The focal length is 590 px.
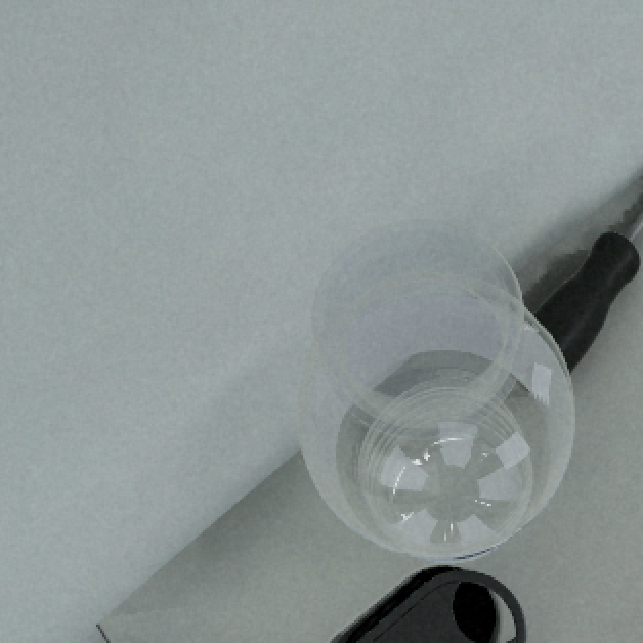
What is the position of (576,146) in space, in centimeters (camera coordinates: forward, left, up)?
(22.5, -10.4, 7.7)

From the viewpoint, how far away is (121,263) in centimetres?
12.8

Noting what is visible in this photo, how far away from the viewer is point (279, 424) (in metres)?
0.245

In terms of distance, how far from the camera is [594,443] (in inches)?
9.81

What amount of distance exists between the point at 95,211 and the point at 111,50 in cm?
3.4

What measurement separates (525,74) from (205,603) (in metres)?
0.260

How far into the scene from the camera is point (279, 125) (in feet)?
0.421

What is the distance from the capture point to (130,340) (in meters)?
0.148

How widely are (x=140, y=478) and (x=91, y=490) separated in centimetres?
2.1

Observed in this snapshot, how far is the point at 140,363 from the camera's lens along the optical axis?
15.7 centimetres

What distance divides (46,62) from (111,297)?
6.1 cm

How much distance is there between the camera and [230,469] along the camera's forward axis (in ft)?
0.803

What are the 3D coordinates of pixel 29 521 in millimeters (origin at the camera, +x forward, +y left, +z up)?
(169, 97, -60)

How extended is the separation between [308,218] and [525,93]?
8.3cm

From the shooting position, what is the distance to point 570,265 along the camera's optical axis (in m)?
0.290

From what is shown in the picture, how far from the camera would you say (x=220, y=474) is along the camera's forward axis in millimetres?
241

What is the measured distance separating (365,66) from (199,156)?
1.70 inches

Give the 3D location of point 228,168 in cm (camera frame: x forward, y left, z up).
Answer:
(12.9, 2.1, 3.4)
